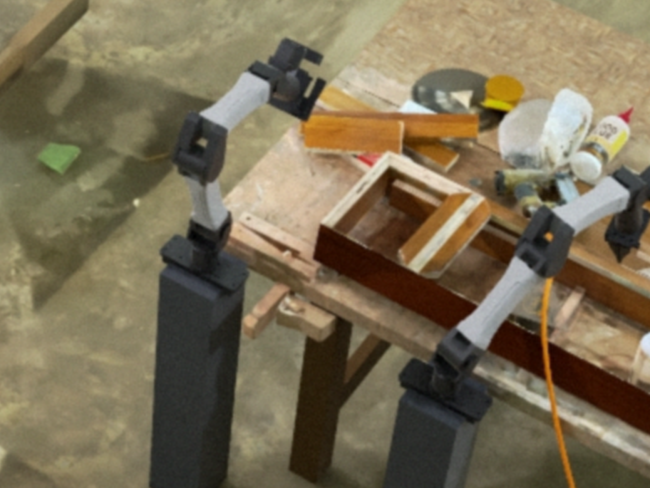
Estimate the distance from the camera to the glue bottle at 610,126. I need it in meters. 4.85 meters
Report the depth value at the brown cross divider at 444,222. I need it in meters. 4.52 meters
What depth would a depth sensor at the camera report for the white plastic bag at 565,141, in meters? 4.76 meters
Work out how far the yellow tub at 508,93 is from the camera's viewpoint. I need it in meters. 4.92 meters
Say the depth of the point at 361,230. I need it in meters. 4.65 meters
Measure the straight-line distance from the yellow tub at 508,93 to the point at 361,230. I need it in meters. 0.56 meters
For my depth test, please say which of the point at 74,438 and the point at 603,366 is the farther object. the point at 74,438
